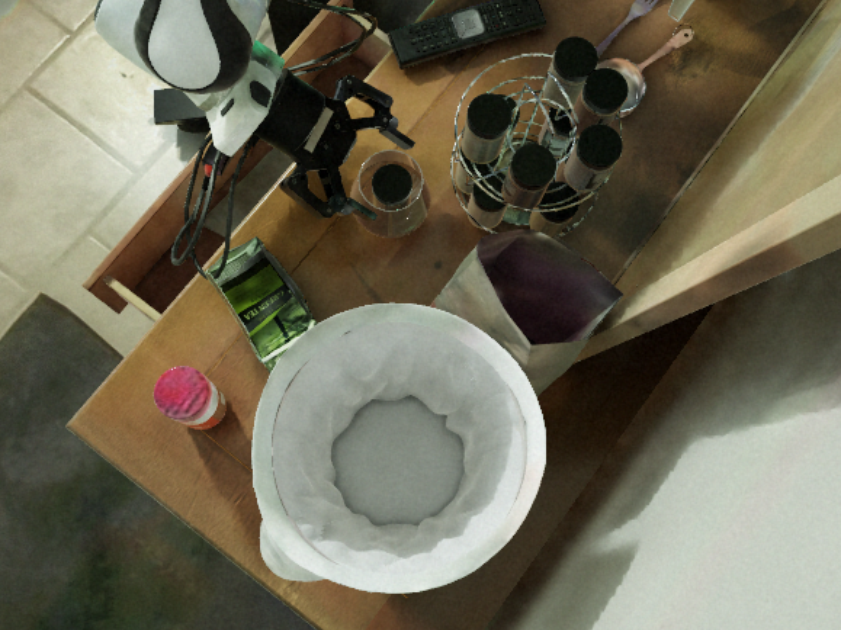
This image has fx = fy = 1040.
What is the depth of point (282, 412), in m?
0.882
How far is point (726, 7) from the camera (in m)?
1.336
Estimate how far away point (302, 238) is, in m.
1.218
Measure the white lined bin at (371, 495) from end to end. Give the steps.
Physical span: about 24.1 cm
Opposite edges: (253, 448), (546, 448)
Apparent span = 546 - 253 = 293 px
